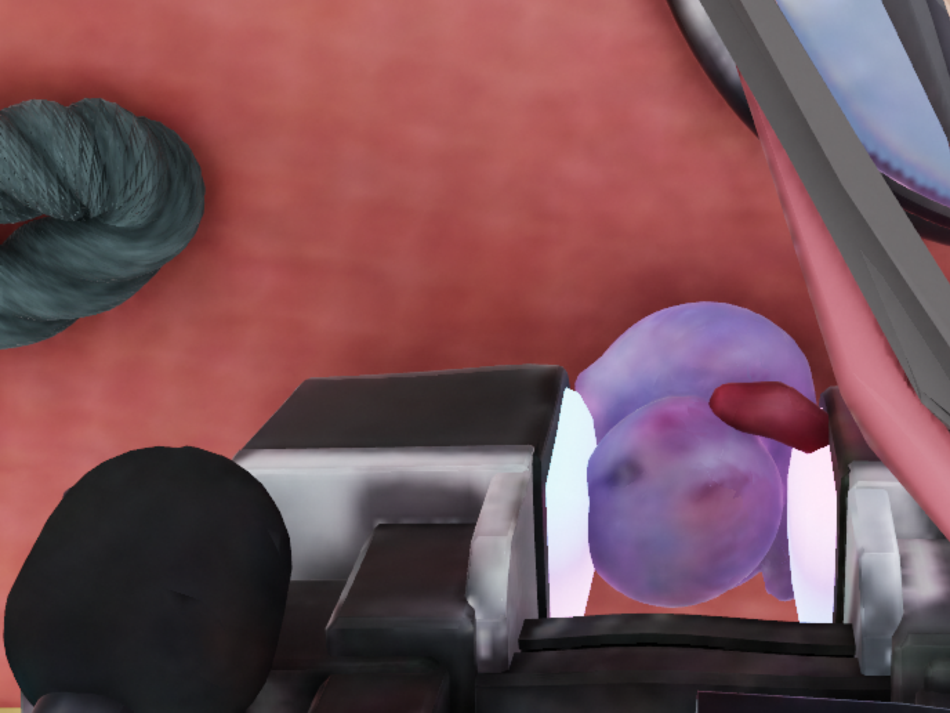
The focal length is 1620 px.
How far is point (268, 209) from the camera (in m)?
0.18
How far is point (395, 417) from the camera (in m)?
0.15
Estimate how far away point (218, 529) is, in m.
0.10
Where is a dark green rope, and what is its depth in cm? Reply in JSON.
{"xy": [147, 201], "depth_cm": 17.2}
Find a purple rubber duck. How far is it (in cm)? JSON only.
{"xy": [692, 451], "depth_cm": 14.9}
